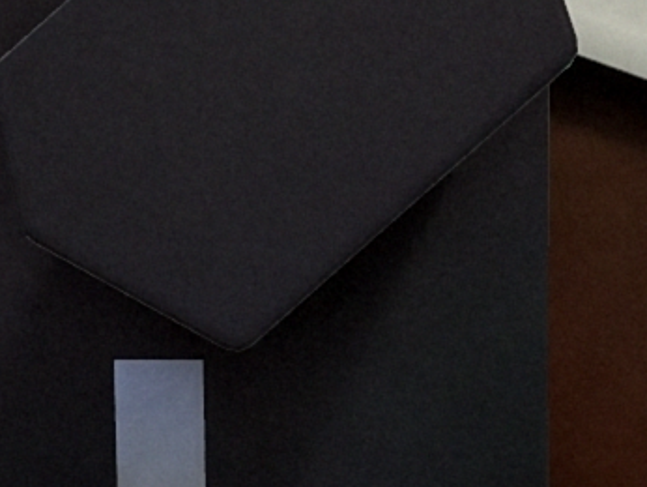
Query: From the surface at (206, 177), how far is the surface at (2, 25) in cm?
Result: Approx. 4.6 cm
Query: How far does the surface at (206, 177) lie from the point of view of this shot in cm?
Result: Approx. 5.6 cm
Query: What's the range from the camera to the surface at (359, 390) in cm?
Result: Approx. 9.0 cm
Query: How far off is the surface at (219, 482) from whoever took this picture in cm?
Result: Approx. 8.9 cm
